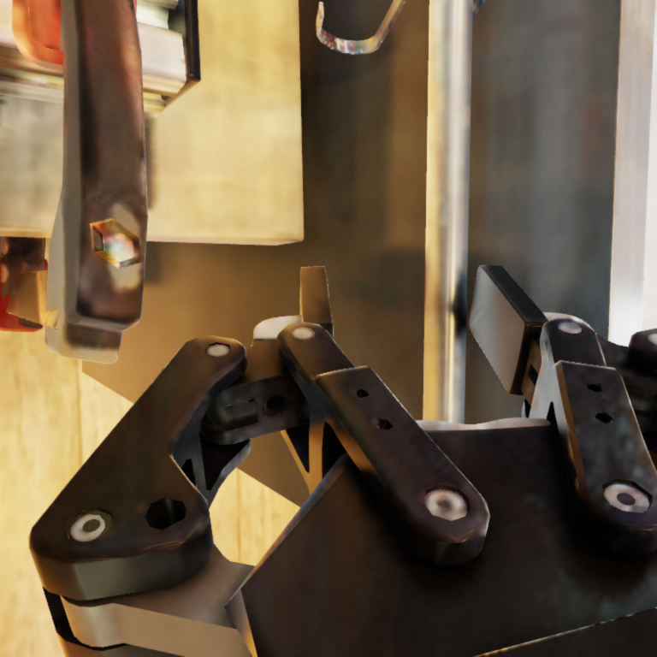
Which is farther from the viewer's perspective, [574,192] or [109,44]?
[574,192]

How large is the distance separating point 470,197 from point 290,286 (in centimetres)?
13.3

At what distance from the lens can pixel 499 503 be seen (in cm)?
8.6

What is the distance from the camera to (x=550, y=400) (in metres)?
0.109

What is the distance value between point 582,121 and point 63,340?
0.522 feet

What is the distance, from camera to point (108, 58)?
14.2 cm

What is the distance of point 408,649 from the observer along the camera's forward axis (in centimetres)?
6.6

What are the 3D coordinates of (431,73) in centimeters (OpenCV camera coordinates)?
(3.1, -7.6, 17.2)

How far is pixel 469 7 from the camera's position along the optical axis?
168 millimetres

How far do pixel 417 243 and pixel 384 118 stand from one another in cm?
5.8

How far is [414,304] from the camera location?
0.231 m

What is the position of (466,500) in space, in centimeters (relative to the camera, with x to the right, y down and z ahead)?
(1.9, 2.3, 7.8)

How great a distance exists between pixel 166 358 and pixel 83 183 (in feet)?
1.221

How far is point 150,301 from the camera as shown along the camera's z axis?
1.727 ft

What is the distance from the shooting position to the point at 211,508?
104.6 cm

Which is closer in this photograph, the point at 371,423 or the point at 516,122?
the point at 371,423

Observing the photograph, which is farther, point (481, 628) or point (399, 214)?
point (399, 214)

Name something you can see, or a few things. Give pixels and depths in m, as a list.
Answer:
- metal hook [388, 20]: 0.196 m
